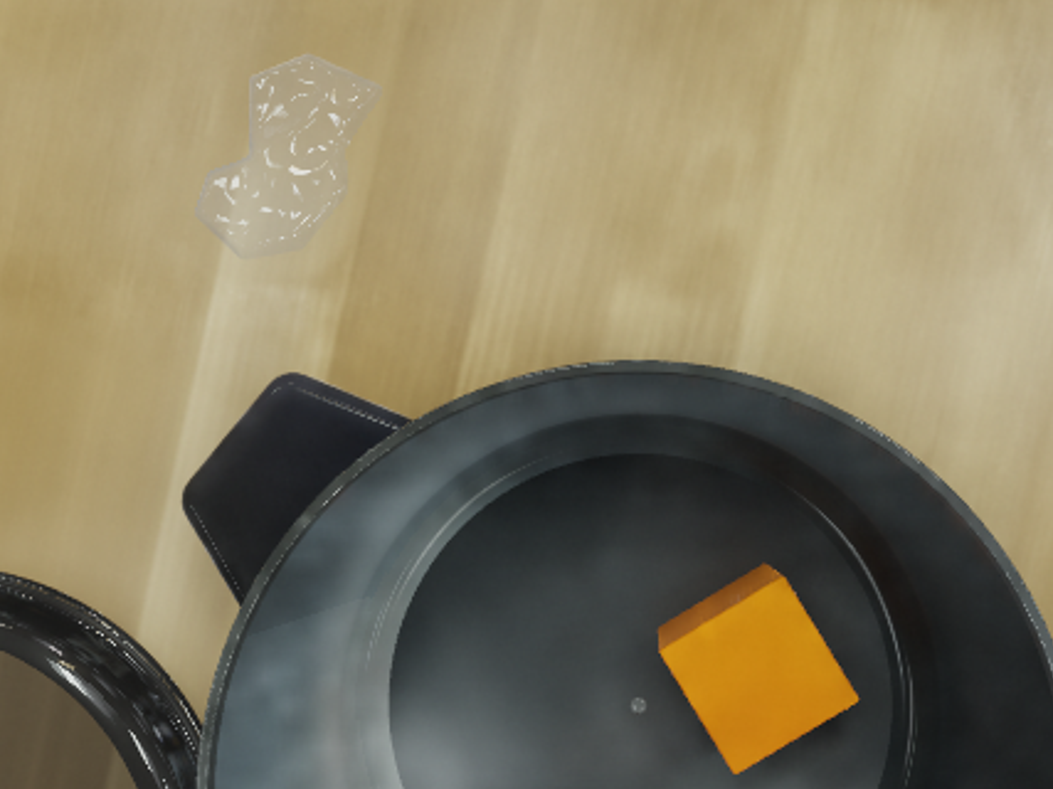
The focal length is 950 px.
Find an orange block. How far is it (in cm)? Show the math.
Pixel: (763, 629)
Endpoints: (690, 705), (815, 629)
Span in the image = √((815 − 690)² + (705 − 629)²) = 146 px
Physical span ≈ 2.5 cm
Distance from the camera = focal length × physical span / span in the image = 950 × 2.5 / 146 = 16.3 cm
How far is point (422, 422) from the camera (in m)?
0.132
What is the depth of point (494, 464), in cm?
18.8
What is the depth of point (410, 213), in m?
0.194
